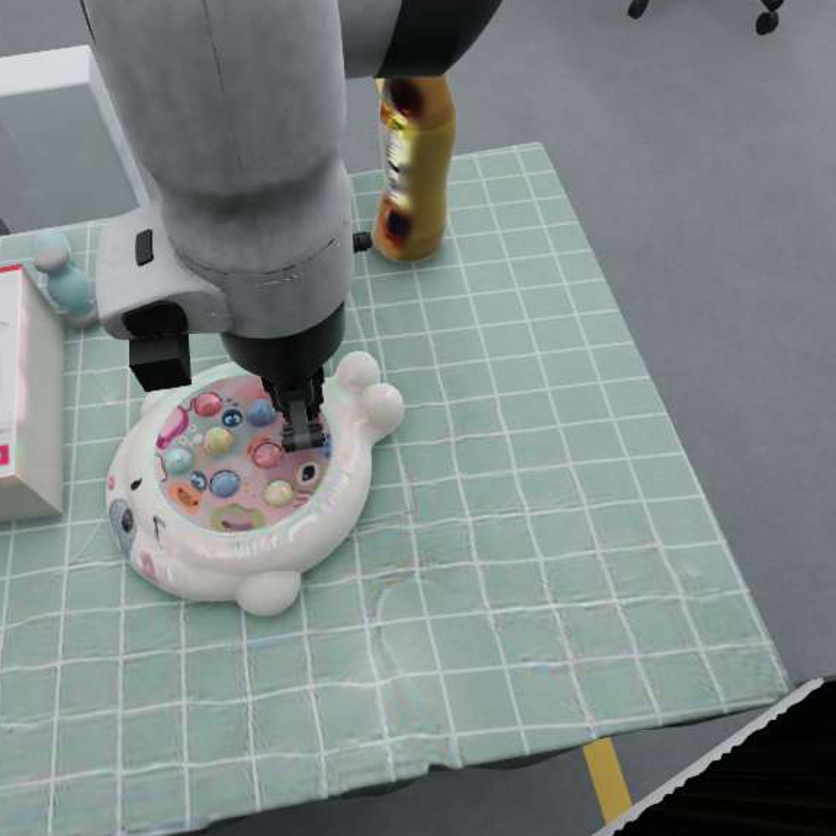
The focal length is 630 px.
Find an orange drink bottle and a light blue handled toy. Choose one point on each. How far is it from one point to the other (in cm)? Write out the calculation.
Orange drink bottle: pixel (410, 145), depth ≈ 50.3 cm
Light blue handled toy: pixel (58, 256), depth ≈ 55.6 cm
Gap across the image ≈ 31.5 cm
Depth gap = 55.6 − 50.3 = 5.3 cm
Total distance = √(gap across the image² + depth gap²) = √(31.5² + 5.3²) = 31.9 cm
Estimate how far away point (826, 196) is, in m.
1.558
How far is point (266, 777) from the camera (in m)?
0.437
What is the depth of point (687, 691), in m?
0.449
